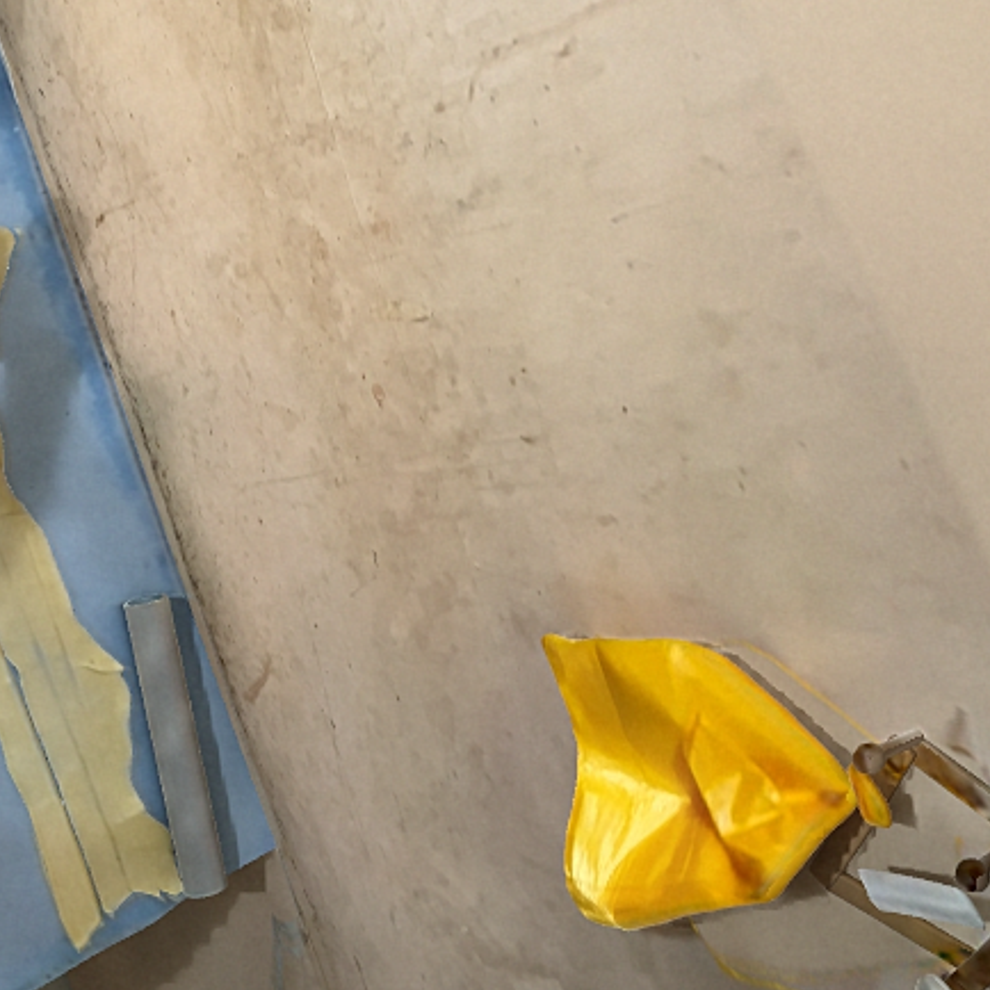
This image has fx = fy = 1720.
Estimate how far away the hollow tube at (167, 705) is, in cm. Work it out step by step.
Actual size ≈ 31.0 cm
Edge pixels: (145, 595), (207, 896)
Size in pixels = sqrt((207 - 145)^2 + (896 - 595)^2) = 307 px
Depth = focal length * actual size / size in pixels = 1720 * 31.0 / 307 = 173.7 cm
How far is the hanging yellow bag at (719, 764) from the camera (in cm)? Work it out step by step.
Actual size ≈ 17.0 cm
Edge pixels: (708, 648), (734, 907)
Size in pixels = sqrt((734 - 708)^2 + (907 - 648)^2) = 260 px
Depth = focal length * actual size / size in pixels = 1720 * 17.0 / 260 = 112.5 cm
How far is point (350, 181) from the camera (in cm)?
133.8
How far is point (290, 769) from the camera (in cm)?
174.2
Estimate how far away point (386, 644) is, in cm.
152.1
